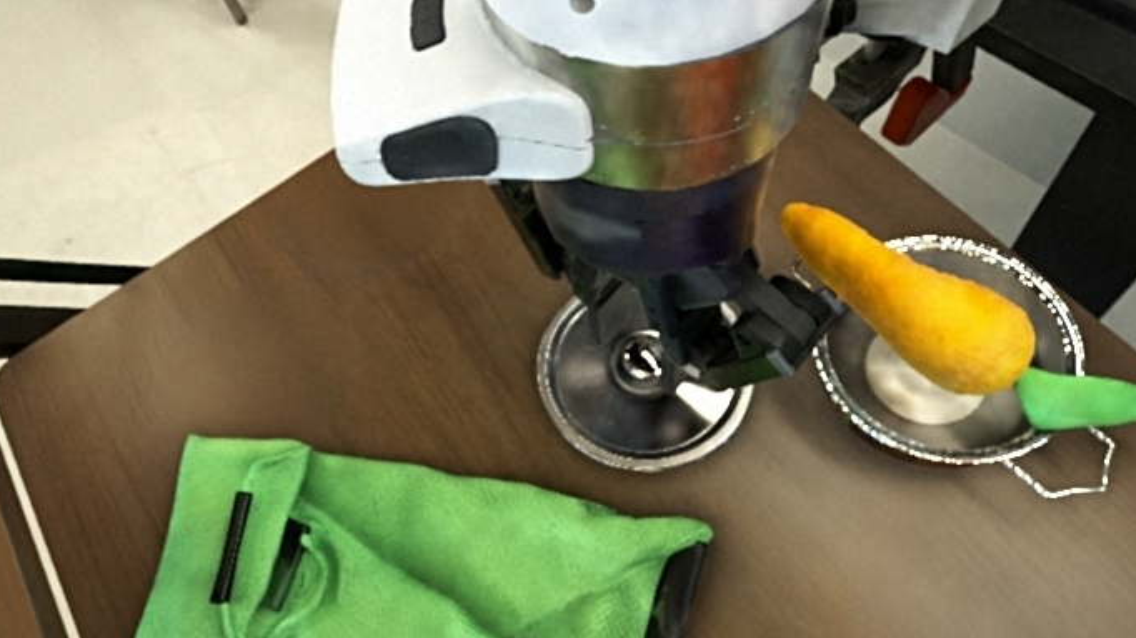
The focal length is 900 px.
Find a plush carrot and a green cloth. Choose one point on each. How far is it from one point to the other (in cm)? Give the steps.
Plush carrot: at (928, 307), depth ≈ 34.5 cm
Green cloth: at (405, 605), depth ≈ 37.2 cm
Offset across the image ≈ 23.7 cm
Depth offset = 37.2 − 34.5 = 2.7 cm
Straight-line distance = √(offset across the image² + depth offset²) = √(23.7² + 2.7²) = 23.9 cm
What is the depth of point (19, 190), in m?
1.547
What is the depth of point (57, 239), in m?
1.477
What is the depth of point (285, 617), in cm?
37.6
